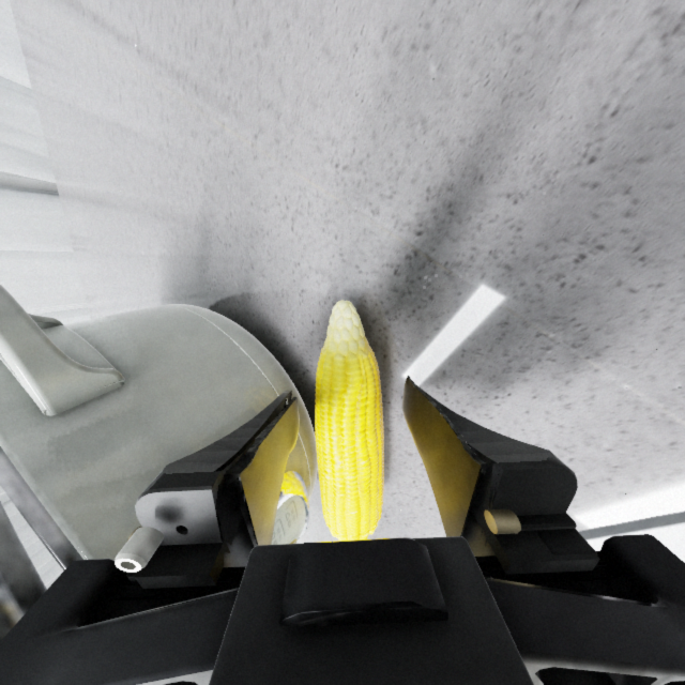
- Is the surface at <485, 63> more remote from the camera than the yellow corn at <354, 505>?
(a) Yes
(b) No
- b
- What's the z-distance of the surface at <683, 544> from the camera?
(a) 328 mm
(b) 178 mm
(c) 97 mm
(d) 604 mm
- b
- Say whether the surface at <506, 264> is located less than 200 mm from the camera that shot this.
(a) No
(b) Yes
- b
